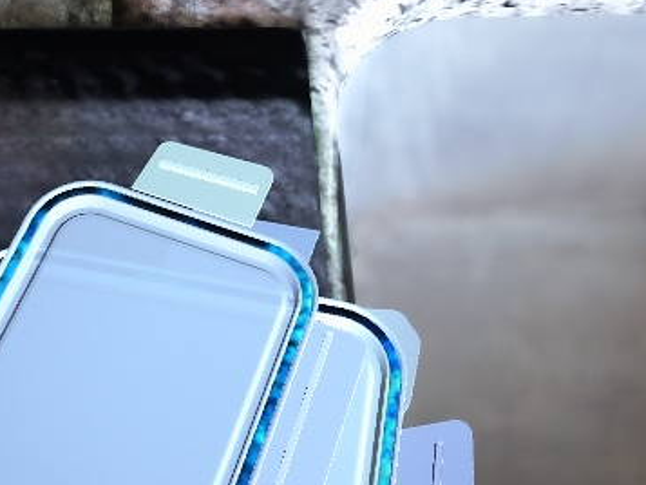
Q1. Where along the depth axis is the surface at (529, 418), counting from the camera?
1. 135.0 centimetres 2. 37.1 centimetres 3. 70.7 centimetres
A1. 3

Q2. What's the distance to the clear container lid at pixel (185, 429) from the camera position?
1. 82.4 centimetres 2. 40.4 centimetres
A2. 2

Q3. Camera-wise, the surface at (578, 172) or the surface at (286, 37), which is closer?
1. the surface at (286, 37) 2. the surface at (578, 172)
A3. 1

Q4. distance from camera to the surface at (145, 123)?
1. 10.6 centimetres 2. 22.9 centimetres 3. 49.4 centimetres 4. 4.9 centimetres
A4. 3

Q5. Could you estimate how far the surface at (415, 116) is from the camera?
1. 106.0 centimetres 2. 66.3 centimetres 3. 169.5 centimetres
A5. 2

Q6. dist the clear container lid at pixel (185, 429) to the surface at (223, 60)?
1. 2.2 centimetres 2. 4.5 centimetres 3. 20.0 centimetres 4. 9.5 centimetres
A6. 3

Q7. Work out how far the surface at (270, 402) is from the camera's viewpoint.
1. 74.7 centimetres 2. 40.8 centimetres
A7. 2

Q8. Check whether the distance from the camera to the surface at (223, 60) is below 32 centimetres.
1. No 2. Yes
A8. 1

